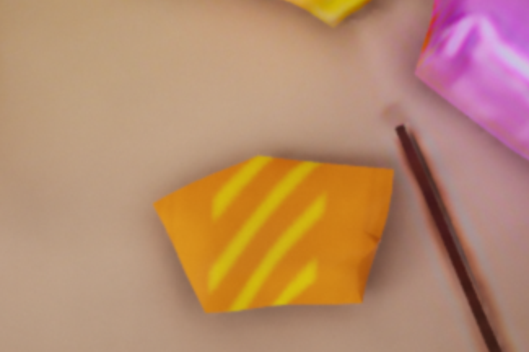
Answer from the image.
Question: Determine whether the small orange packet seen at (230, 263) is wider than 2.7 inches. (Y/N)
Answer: N

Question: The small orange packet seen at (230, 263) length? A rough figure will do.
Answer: 2 inches.

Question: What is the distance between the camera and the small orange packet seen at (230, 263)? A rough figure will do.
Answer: It's about 5 inches away.

